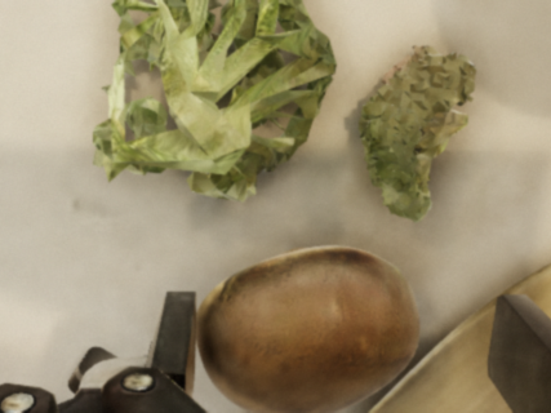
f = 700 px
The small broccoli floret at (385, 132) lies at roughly 0.16 metres from the camera.
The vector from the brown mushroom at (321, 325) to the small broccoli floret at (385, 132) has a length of 0.04 metres.
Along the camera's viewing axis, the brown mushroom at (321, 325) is 0.15 metres out.
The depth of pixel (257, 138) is 0.17 metres.
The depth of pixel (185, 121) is 0.14 metres.
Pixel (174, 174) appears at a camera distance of 0.19 metres.
